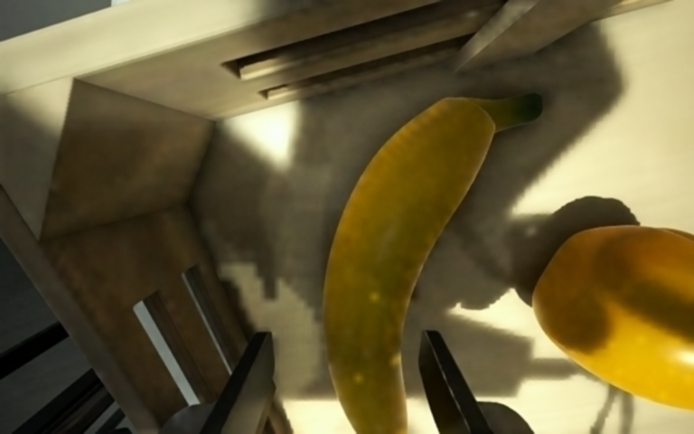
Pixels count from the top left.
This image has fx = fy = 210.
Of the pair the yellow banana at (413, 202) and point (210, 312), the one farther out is point (210, 312).
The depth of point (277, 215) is 10 centimetres.
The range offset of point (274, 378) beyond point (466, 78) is 4 centimetres.
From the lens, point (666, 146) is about 9 centimetres away.
